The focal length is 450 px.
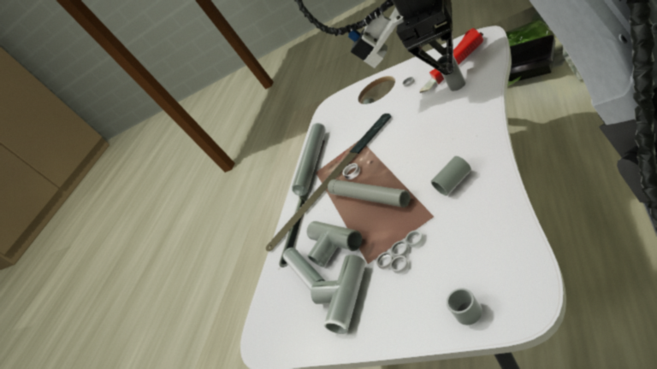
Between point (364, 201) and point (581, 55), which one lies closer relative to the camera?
point (581, 55)

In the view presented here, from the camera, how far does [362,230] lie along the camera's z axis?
57.7cm

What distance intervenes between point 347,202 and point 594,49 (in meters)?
0.396

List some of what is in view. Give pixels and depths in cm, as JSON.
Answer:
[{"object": "grey tee fitting", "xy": [336, 315], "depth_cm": 47.2}, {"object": "short grey pipe", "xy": [475, 314], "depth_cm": 40.2}, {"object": "long grey pipe", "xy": [304, 174], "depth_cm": 70.9}, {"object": "saw", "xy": [290, 225], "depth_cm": 67.0}, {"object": "black box", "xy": [537, 55], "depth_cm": 93.4}]

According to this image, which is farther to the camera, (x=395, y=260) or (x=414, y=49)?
(x=414, y=49)

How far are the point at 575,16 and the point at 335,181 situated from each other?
406mm

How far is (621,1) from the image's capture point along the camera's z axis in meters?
0.263

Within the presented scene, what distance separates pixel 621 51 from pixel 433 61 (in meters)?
0.373

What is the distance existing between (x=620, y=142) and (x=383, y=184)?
336 millimetres

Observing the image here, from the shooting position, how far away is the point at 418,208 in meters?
0.547

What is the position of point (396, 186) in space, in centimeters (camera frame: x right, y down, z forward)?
(9.1, 0.3, 59.9)

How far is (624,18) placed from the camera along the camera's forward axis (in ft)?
0.862

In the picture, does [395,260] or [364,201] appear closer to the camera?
[395,260]

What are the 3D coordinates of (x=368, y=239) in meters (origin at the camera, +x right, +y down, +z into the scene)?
(0.050, 0.069, 0.559)

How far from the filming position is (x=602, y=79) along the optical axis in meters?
0.285

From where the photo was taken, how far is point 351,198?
25.04 inches

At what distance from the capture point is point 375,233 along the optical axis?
560 mm

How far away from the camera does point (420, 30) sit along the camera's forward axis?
57.9 cm
